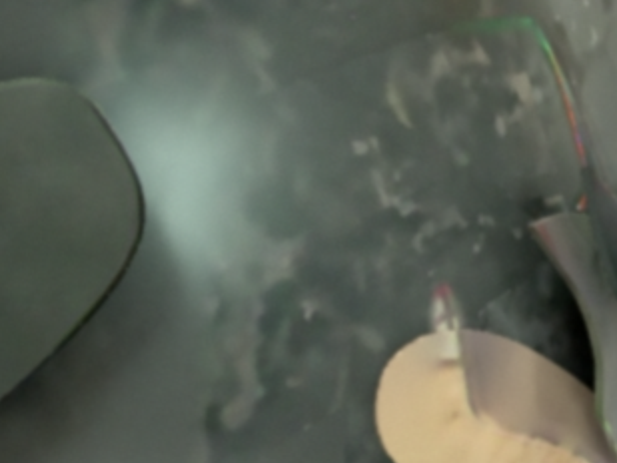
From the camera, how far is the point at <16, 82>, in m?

It's 0.138 m away.

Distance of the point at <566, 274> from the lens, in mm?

Approximately 200 mm.

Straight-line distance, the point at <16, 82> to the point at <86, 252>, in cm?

I get 4.1 cm.

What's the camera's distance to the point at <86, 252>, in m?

It's roughly 0.150 m from the lens.

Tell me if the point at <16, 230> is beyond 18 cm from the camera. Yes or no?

No.

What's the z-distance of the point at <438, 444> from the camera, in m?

It's 0.207 m away.

